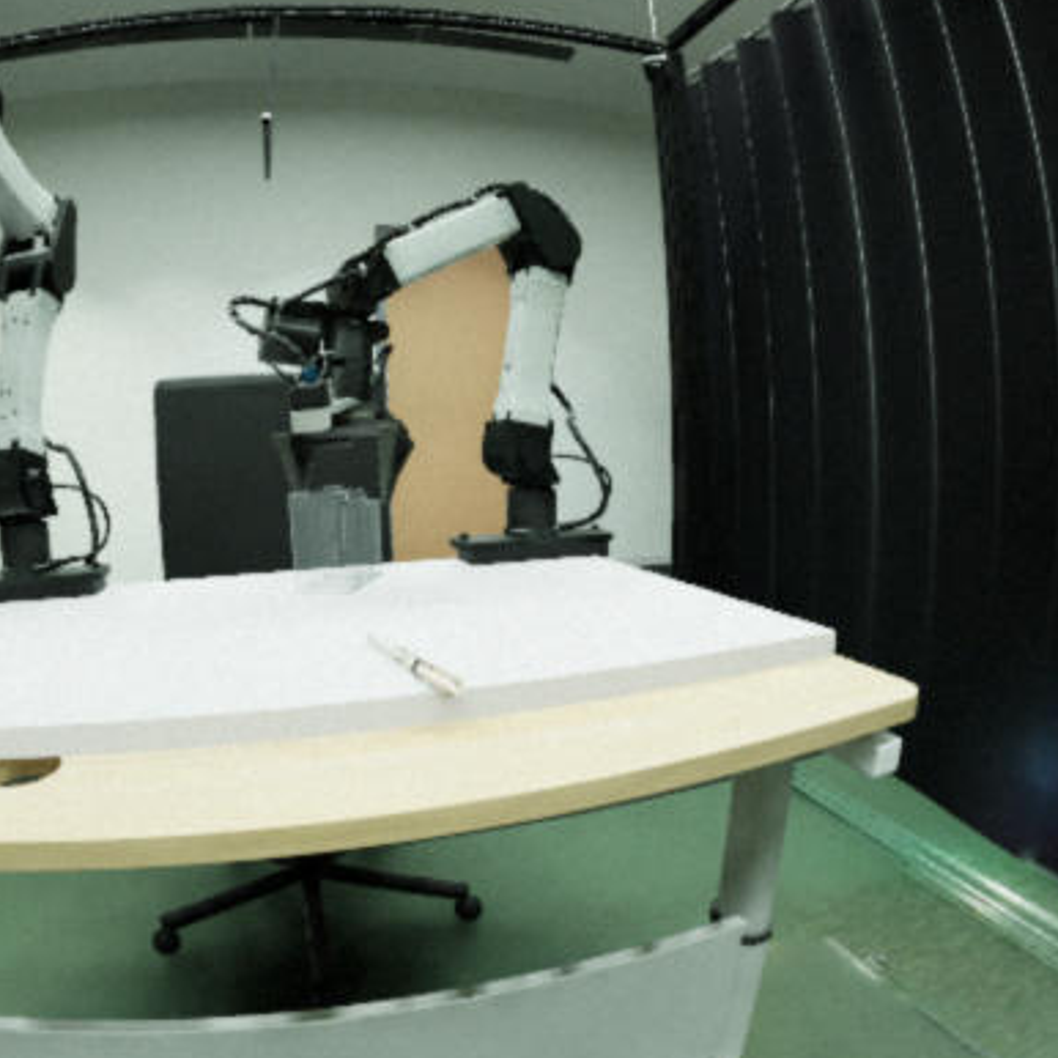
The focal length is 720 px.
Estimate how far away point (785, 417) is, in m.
1.913
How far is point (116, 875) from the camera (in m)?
1.196
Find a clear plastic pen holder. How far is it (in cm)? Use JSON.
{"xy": [346, 533], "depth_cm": 69.6}
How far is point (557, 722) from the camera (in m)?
0.406
